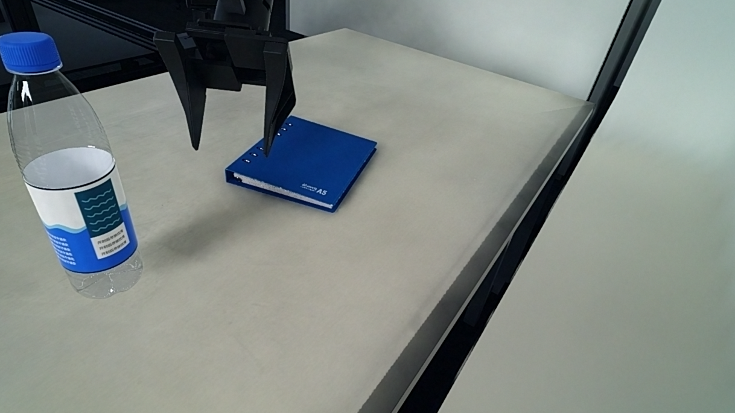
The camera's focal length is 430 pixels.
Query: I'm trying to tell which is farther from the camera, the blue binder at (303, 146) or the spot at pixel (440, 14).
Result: the spot at pixel (440, 14)
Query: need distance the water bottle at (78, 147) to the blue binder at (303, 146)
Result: 34.1 centimetres
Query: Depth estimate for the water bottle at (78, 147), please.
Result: 31.3 centimetres
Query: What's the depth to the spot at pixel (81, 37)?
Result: 97.7 centimetres
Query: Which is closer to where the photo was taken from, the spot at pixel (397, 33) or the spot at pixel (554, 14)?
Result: the spot at pixel (554, 14)
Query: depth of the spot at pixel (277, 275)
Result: 44.5 centimetres
